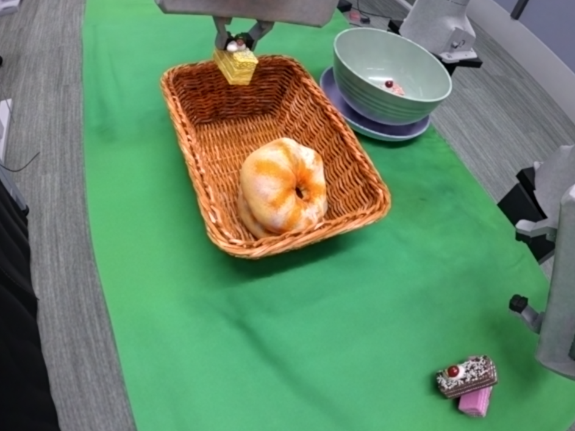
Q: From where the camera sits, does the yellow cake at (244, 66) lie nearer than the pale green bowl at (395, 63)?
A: Yes.
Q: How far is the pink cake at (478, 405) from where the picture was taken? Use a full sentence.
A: The camera sees the pink cake at (478, 405) at a depth of 328 mm.
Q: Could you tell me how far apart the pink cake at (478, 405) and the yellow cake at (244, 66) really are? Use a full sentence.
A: Taking depth into account, the pink cake at (478, 405) and the yellow cake at (244, 66) are 442 mm apart.
